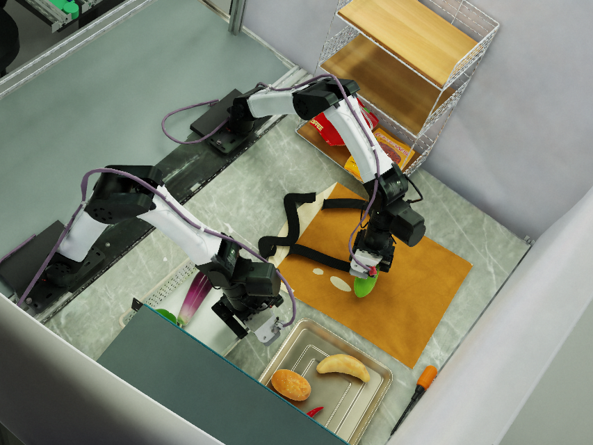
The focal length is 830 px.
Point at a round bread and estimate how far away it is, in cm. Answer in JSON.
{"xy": [282, 382], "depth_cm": 174.5}
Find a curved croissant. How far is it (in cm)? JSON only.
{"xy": [350, 368], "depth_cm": 179.5}
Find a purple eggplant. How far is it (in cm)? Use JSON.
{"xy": [197, 295], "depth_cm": 182.1}
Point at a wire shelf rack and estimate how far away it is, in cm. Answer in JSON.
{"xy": [393, 45], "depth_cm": 181.1}
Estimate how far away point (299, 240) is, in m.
1.985
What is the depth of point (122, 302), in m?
1.819
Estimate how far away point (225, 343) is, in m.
1.808
